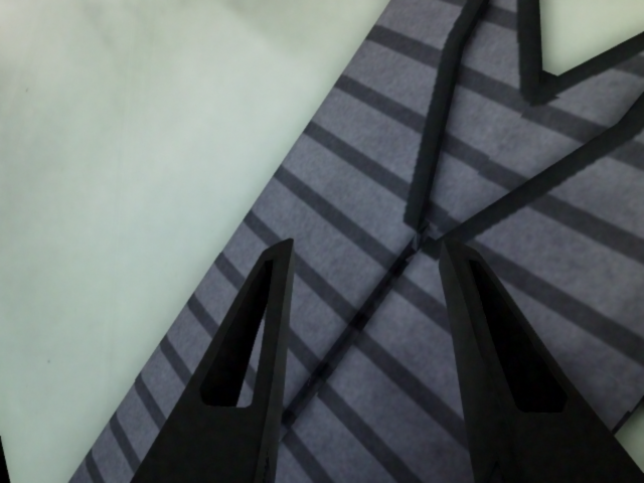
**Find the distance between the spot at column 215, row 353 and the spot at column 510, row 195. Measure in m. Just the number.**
0.126

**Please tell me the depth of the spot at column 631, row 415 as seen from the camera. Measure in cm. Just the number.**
14.4

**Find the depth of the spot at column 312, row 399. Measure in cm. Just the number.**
19.5

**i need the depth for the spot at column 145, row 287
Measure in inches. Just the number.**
11.0

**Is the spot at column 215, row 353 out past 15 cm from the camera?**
no

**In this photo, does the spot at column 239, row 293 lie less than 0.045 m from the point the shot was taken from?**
no

